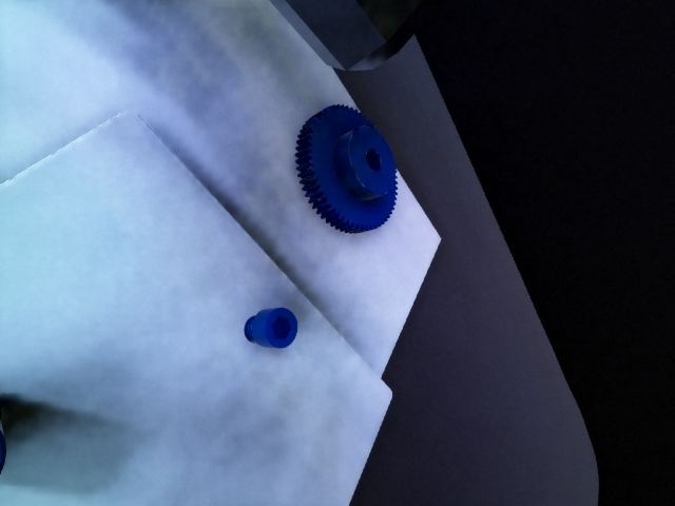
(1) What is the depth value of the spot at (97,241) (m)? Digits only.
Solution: 0.098
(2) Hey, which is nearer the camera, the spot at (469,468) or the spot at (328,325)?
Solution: spot at (328,325)
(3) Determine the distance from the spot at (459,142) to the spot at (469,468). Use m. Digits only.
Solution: 0.234
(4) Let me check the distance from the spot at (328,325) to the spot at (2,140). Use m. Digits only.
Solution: 0.114
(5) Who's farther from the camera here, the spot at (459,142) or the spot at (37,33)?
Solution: spot at (459,142)
